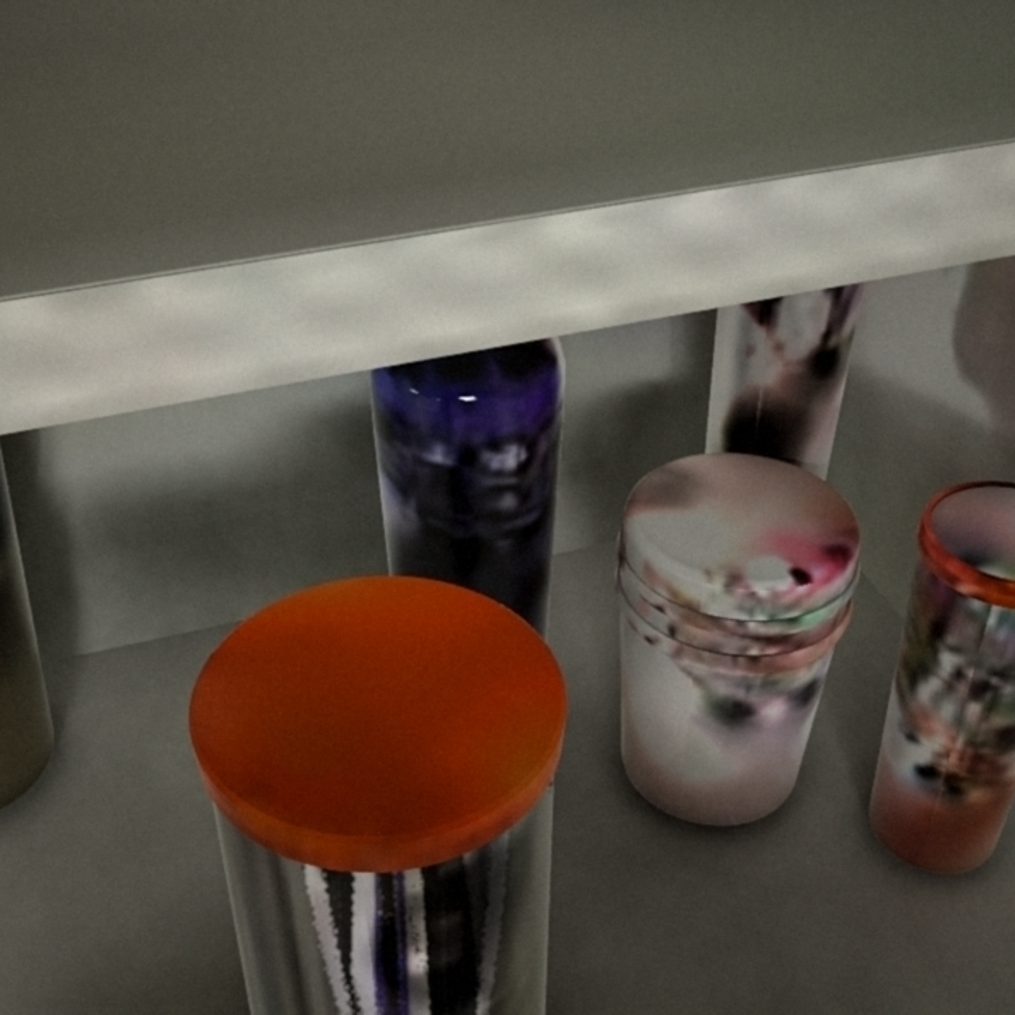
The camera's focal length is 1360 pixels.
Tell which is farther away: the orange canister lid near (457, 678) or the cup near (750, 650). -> the cup
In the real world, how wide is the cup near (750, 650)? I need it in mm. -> 60 mm
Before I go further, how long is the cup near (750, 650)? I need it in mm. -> 112 mm
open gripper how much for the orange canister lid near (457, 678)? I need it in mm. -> 74 mm
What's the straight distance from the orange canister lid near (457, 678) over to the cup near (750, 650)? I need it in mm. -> 118 mm
